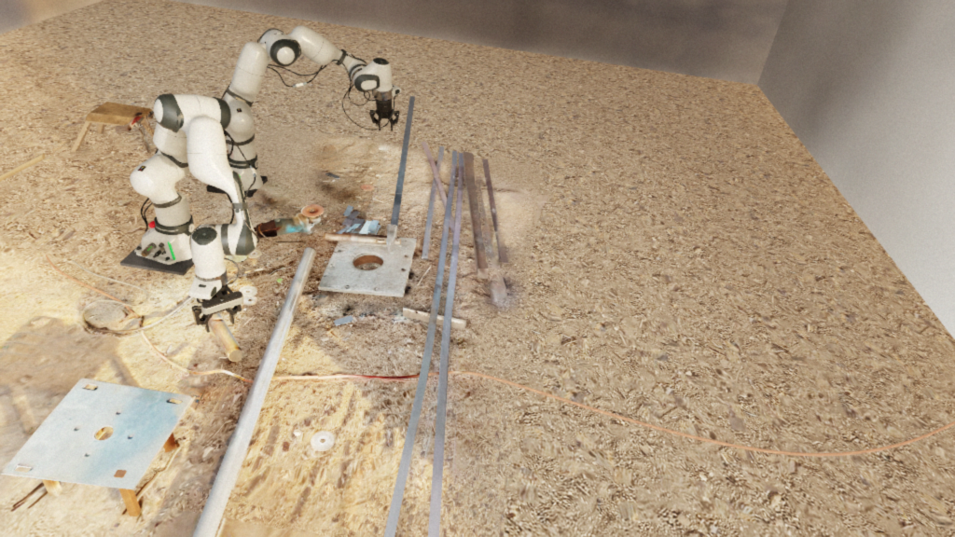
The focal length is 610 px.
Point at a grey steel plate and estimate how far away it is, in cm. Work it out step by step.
Position in the image: (380, 281)
Edge pixels: (329, 260), (410, 267)
Span in the image = √((410 − 329)² + (267 − 260)²) = 81 px
True span ≈ 30.3 cm
Distance = focal length × true span / span in the image = 610 × 30.3 / 81 = 228.2 cm
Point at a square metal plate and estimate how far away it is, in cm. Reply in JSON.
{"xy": [125, 458], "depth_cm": 144.2}
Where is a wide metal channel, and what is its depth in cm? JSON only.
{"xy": [479, 246], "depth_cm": 252.9}
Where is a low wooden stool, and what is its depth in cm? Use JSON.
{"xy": [114, 117], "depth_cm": 281.2}
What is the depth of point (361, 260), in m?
2.357
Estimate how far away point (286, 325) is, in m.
2.014
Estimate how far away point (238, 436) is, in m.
1.642
